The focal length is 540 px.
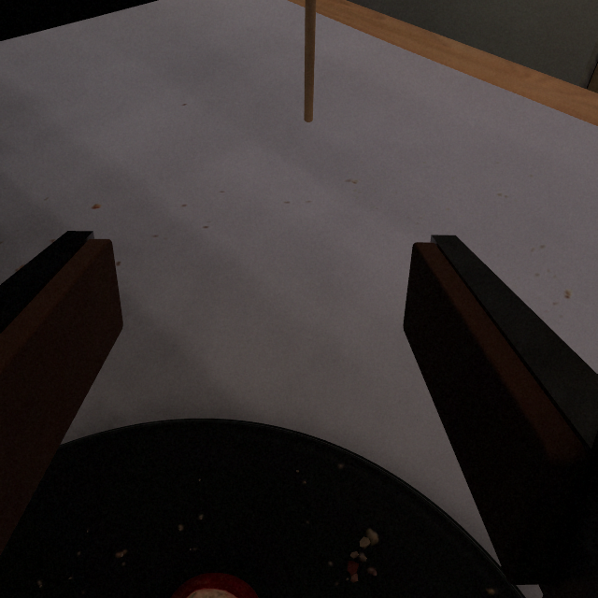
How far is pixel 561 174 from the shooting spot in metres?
0.324

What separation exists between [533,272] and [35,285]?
0.249 metres

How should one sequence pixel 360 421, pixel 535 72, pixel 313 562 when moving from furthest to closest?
pixel 535 72 > pixel 360 421 > pixel 313 562

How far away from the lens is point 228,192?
0.304 meters

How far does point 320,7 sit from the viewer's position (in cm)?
56.7

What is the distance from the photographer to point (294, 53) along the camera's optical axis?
17.09 inches

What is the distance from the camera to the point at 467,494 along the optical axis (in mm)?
187

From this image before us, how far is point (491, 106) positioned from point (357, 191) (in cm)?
14.4

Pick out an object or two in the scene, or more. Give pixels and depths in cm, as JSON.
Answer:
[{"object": "pale wooden skewer", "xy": [312, 24], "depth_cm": 13.8}]

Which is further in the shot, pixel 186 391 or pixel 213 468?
pixel 186 391

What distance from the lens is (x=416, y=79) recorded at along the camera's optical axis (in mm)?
406

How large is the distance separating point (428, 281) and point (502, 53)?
1.586 meters

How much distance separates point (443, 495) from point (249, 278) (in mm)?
128

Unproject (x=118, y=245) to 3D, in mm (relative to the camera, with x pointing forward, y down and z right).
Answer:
(272, -27, -91)

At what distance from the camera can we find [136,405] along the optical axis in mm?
209

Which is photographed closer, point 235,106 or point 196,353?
point 196,353

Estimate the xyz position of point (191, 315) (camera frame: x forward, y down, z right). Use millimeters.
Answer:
(241, 7, -48)

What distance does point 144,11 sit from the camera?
1.602 feet
